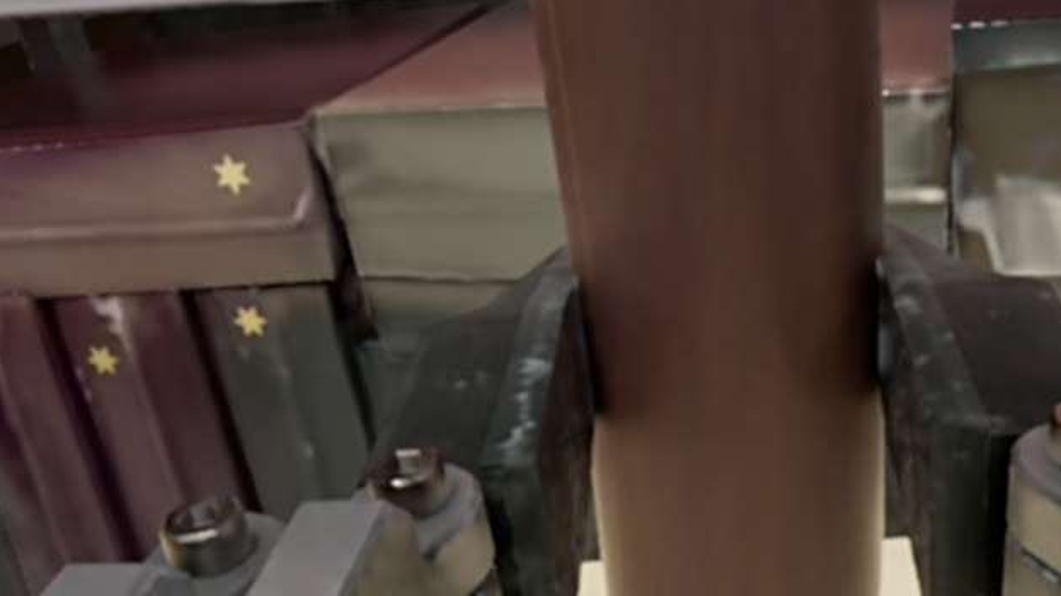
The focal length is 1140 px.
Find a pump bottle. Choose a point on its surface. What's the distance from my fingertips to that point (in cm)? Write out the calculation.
Where the fingertips would meet: at (725, 253), depth ≈ 14.3 cm
Pump bottle: at (692, 55), depth ≈ 9.8 cm
Forward = object depth - fingertip depth = 9.8 - 14.3 = -4.5 cm
Right of the fingertips ≈ -0.6 cm
Down from the fingertips ≈ -1.5 cm
Distance = sqrt(forward^2 + right^2 + down^2) = sqrt((-4.5)^2 + (-0.6)^2 + (-1.5)^2) = 4.8 cm
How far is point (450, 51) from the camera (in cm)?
47.4
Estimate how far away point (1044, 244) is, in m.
0.369
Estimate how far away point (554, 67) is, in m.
0.108
